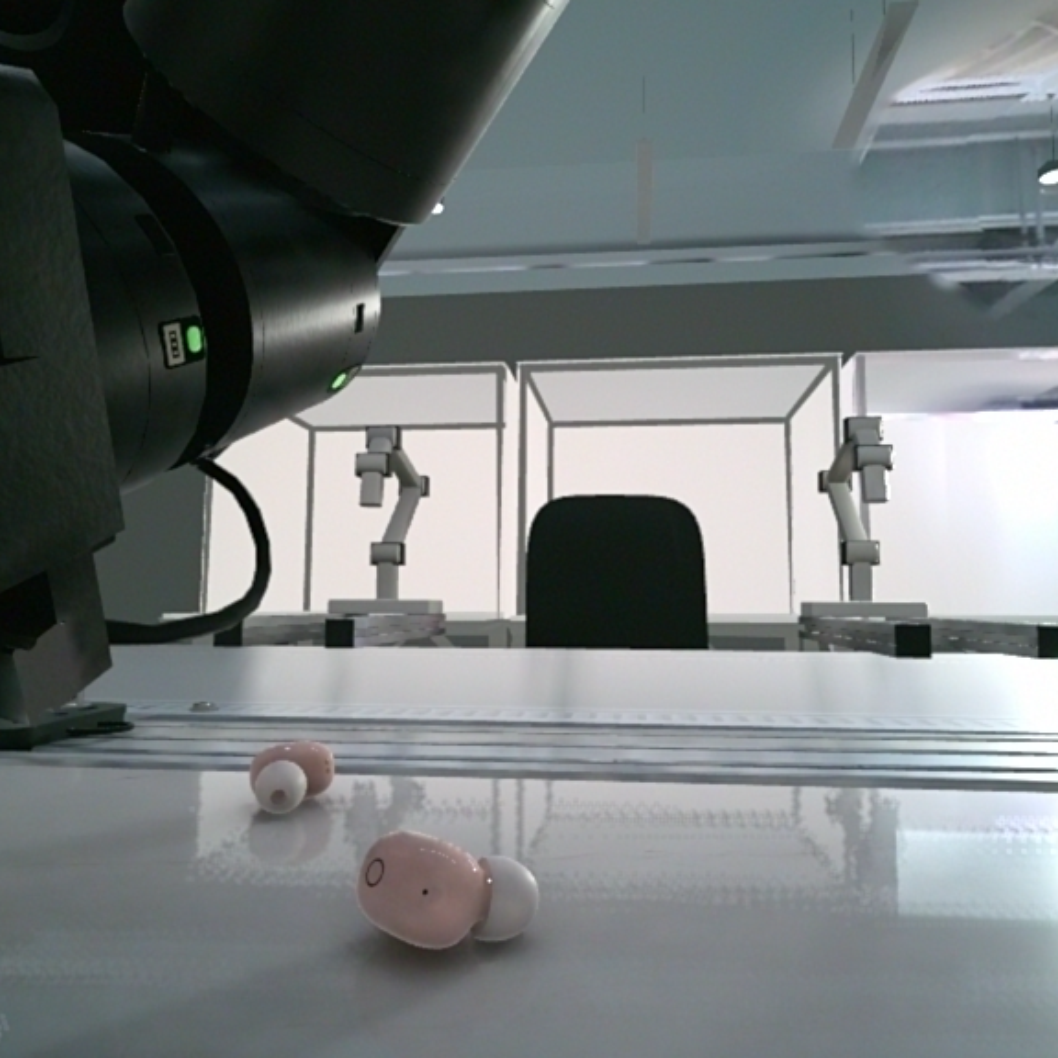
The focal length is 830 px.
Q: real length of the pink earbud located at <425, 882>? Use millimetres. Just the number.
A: 27
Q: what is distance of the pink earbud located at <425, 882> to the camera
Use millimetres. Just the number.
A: 120
